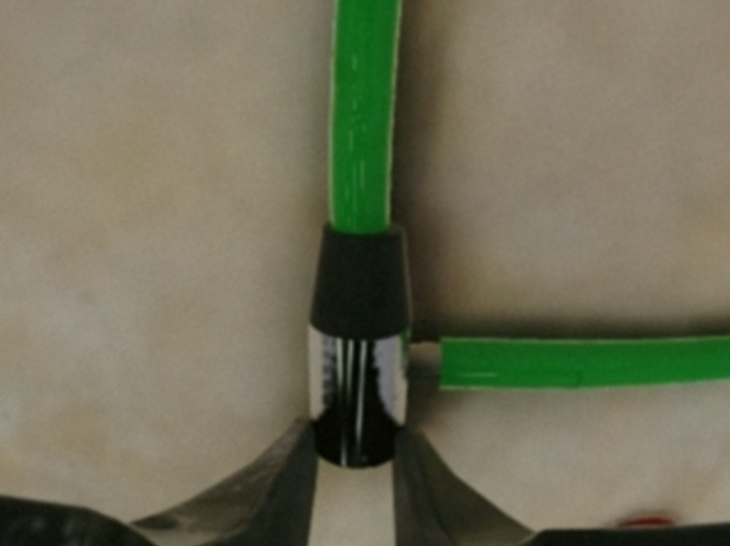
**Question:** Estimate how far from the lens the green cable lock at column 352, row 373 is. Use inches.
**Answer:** About 4.8 in

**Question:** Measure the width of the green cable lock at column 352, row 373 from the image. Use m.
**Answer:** About 0.022 m

